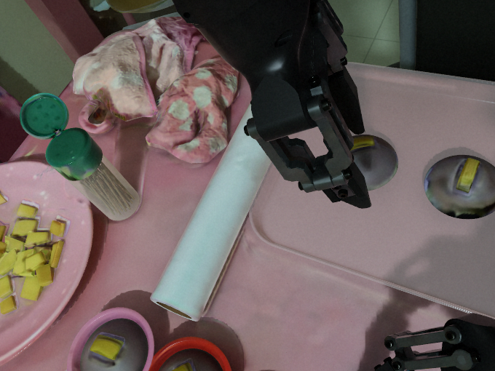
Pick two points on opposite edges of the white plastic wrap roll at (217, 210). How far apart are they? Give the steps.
Actual size: about 4.5 cm
Edges: (199, 201), (243, 223)
Size in pixels = sqrt((243 - 199)^2 + (223 - 201)^2) = 49 px
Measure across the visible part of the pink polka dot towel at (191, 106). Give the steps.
Actual size: about 8.3 cm
Edges: (157, 97), (226, 116)
Size in pixels = sqrt((226 - 157)^2 + (116 - 97)^2) = 72 px
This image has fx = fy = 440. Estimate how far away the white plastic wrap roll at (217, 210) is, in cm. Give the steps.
Distance from the camera = focal length * actual size / size in pixels = 440 * 4.5 / 49 = 40.4 cm
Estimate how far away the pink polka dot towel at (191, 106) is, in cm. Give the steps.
Distance from the camera = focal length * actual size / size in pixels = 440 * 8.3 / 72 = 50.7 cm
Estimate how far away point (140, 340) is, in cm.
37.6
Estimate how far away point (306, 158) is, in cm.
23.4
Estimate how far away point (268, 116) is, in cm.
19.7
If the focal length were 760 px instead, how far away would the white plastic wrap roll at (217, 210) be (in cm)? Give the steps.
Distance from the camera = focal length * actual size / size in pixels = 760 * 4.5 / 49 = 69.8 cm
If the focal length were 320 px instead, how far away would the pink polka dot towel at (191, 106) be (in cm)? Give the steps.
Distance from the camera = focal length * actual size / size in pixels = 320 * 8.3 / 72 = 36.9 cm
